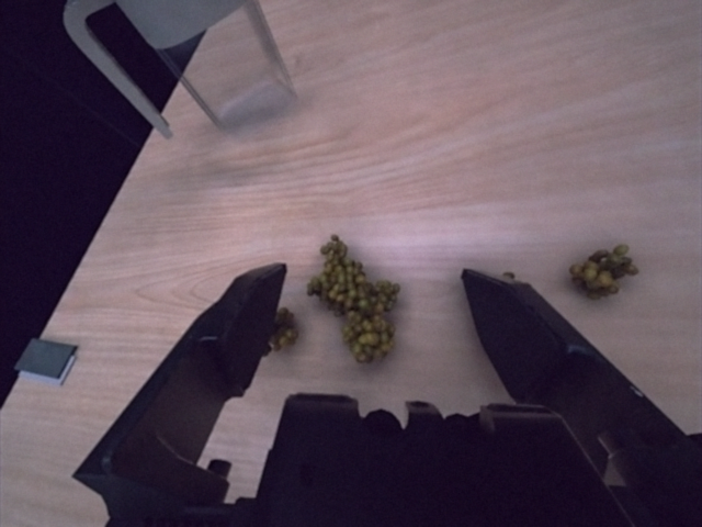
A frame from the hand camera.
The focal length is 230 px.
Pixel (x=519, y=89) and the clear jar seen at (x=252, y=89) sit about 18.5 cm from each other.
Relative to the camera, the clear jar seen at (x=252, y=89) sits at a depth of 16.7 cm.
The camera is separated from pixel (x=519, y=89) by 15.4 cm.
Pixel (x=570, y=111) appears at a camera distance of 13.8 cm.
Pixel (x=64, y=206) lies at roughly 87.6 cm from the camera.
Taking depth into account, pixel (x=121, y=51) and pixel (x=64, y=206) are 72.0 cm apart.
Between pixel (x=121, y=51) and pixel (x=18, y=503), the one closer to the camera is pixel (x=18, y=503).
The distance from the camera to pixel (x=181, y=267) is 15.6 cm.
